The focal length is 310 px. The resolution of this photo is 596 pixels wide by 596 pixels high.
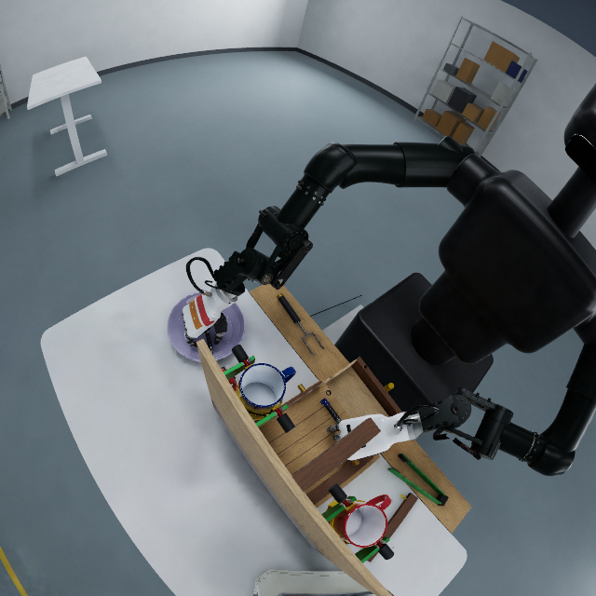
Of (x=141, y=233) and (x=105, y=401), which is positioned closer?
(x=105, y=401)

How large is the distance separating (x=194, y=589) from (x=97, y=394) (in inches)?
19.90

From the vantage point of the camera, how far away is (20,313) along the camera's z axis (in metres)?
1.29

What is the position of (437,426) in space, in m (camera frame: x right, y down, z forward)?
(0.241, 0.222, 0.465)

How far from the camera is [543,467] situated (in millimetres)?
371

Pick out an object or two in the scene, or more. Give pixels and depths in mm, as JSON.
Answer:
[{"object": "wooden box", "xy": [304, 453], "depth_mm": 598}, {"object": "light-brown wooden slab", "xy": [327, 360], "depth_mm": 784}, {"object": "fork", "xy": [290, 309], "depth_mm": 823}, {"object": "blue mug", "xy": [263, 382], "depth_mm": 535}, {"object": "red mug", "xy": [370, 522], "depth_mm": 404}]

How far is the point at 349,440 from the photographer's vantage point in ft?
1.05

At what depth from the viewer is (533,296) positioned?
425 mm

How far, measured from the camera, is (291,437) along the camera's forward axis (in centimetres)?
61.2

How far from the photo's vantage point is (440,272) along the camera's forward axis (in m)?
2.11

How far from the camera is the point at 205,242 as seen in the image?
71.78 inches

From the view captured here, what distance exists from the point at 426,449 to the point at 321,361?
1.08m

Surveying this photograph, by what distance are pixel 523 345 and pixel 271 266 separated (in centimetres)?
50.8

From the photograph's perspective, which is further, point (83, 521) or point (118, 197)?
point (118, 197)

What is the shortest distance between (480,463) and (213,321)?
5.598 feet

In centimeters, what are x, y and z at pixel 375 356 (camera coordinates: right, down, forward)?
(21.3, 15.9, 81.4)

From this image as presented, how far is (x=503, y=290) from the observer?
47.3 cm

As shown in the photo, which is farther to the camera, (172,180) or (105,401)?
(172,180)
